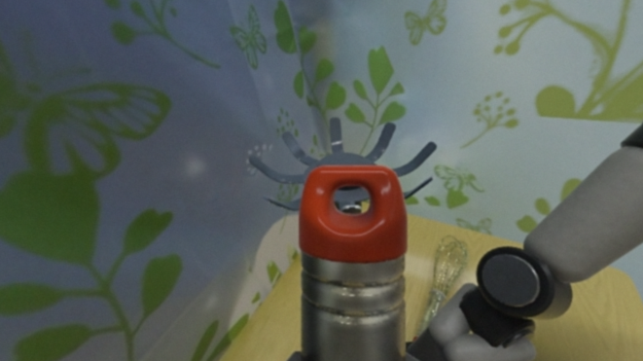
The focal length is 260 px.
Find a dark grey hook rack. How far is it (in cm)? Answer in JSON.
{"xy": [387, 134], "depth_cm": 15.2}
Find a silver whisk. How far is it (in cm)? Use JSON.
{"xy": [374, 248], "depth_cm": 5.2}
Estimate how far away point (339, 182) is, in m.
0.062
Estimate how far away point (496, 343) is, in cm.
25.9
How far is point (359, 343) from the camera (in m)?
0.052
